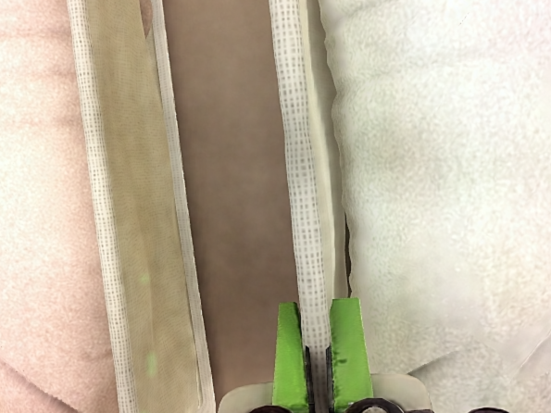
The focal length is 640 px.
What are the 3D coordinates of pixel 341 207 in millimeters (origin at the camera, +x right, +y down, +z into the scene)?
(25, 1, 247)

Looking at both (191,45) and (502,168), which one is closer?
(502,168)

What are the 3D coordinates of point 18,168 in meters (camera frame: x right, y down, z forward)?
(-0.111, -0.017, 0.275)

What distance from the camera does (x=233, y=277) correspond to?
1.176ft

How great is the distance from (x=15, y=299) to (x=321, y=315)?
18.9 centimetres

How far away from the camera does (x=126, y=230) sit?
0.763 ft

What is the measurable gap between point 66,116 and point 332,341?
0.604 feet

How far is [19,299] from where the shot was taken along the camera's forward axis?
27.9cm

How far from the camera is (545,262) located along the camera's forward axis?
187mm

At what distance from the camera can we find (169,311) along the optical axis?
0.302 m

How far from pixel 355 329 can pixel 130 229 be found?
0.392 feet

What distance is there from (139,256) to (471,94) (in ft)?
0.443

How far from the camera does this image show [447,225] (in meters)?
0.187

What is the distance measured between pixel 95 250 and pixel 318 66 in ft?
0.427

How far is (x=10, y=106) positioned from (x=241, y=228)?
0.137 m

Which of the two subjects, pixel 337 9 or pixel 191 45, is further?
pixel 191 45

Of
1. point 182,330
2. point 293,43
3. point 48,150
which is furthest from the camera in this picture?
point 182,330

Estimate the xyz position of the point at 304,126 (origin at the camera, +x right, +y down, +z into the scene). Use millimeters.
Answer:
(6, -17, 134)

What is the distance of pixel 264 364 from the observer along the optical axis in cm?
36.2

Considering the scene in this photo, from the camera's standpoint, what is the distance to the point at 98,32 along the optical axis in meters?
0.224

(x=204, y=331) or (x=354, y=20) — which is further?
(x=204, y=331)

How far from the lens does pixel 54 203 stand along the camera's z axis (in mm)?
277

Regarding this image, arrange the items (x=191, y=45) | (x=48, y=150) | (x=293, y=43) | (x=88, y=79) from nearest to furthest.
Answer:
(x=293, y=43), (x=88, y=79), (x=48, y=150), (x=191, y=45)
